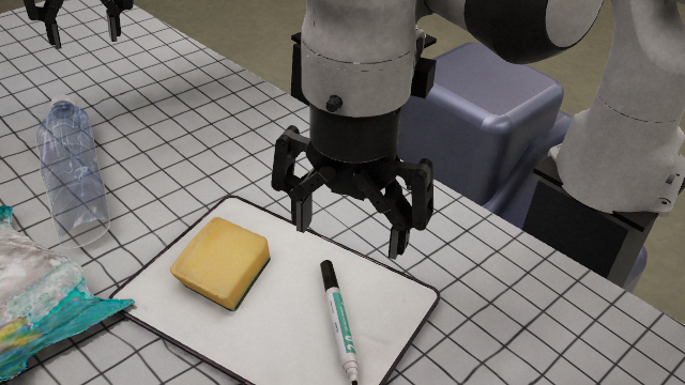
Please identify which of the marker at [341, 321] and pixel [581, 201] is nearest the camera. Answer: the marker at [341, 321]
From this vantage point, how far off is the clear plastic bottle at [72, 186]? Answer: around 86.0 centimeters
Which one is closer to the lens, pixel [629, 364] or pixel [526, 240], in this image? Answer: pixel [629, 364]
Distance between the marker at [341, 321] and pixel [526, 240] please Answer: around 29.5 centimeters
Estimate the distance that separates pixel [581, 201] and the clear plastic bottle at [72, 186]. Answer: around 66.1 centimeters
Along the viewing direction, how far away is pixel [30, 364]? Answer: around 72.2 centimeters
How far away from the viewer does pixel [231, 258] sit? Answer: around 81.1 centimeters
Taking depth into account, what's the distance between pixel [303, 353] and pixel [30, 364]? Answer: around 27.1 centimeters
